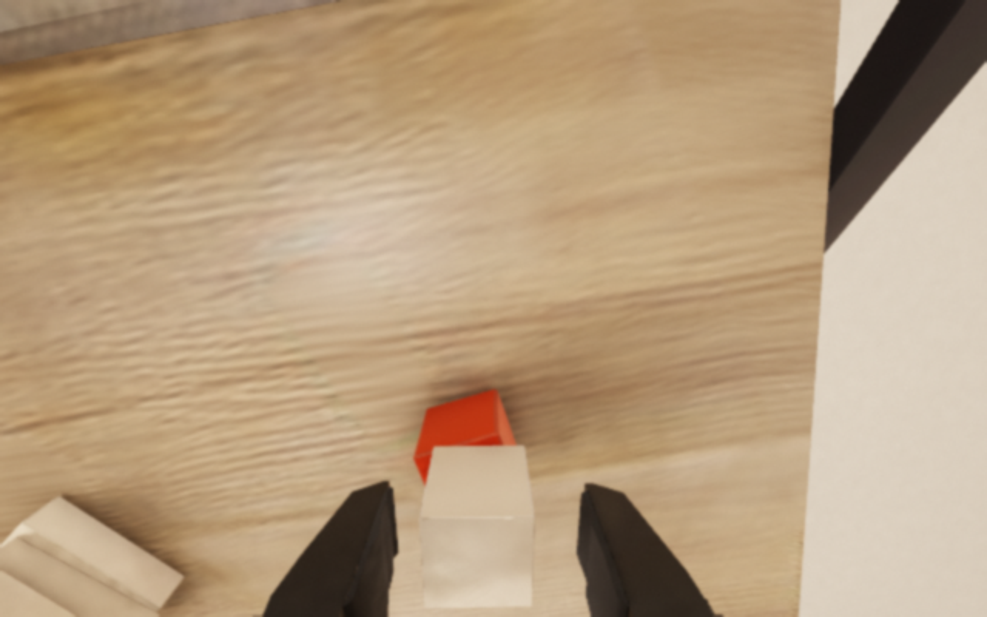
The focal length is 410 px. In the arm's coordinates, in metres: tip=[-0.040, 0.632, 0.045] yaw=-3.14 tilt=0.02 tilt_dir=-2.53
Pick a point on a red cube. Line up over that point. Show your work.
Red cube: pixel (455, 420)
Spot straight below the gripper: (488, 475)
Offset right in the image: about -0.011 m
Offset up in the image: about 0.012 m
Image right, in the arm's axes = (cos(yaw), sin(yaw)) = (cos(-3.14), sin(-3.14)) = (-1.000, -0.002)
Image up, in the arm's axes = (-sin(yaw), cos(yaw)) = (0.002, -1.000)
Move = offset right * image right + offset up * image up = -0.011 * (-1.000, -0.002) + 0.012 * (0.002, -1.000) = (0.011, -0.012) m
New position = tip + move = (-0.040, 0.632) + (0.011, -0.012) = (-0.029, 0.620) m
Length of the move = sqrt(0.011^2 + (-0.012)^2) = 0.016 m
Lined up to begin with (within 0.02 m)? 0.016 < 0.02, so yes
